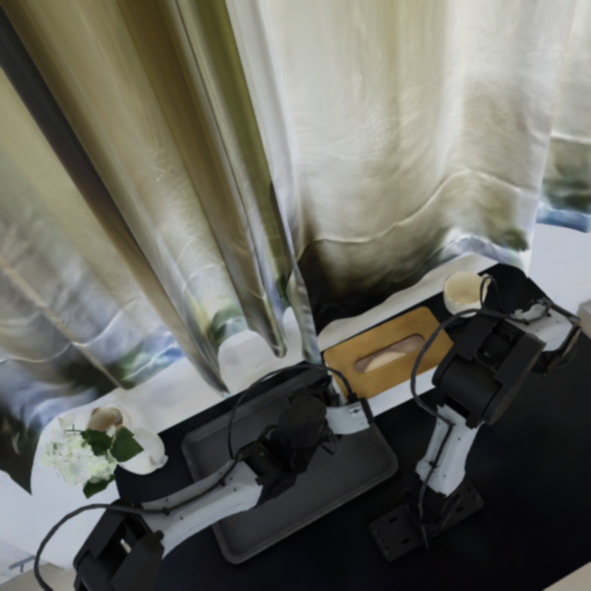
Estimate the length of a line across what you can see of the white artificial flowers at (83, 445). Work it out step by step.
True size ~ 11.5 cm
Endpoints: (60, 425), (113, 471)
Apparent size = sqrt((113 - 60)**2 + (471 - 425)**2) = 70 px
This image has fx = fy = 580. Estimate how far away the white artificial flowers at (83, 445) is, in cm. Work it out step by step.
Depth = focal length * true size / apparent size = 580 * 11.5 / 70 = 95.3 cm
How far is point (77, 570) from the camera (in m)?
0.750
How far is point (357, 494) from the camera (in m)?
1.075
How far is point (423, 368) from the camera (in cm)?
103.7
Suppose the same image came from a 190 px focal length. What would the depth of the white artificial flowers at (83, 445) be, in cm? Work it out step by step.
Depth = focal length * true size / apparent size = 190 * 11.5 / 70 = 31.2 cm
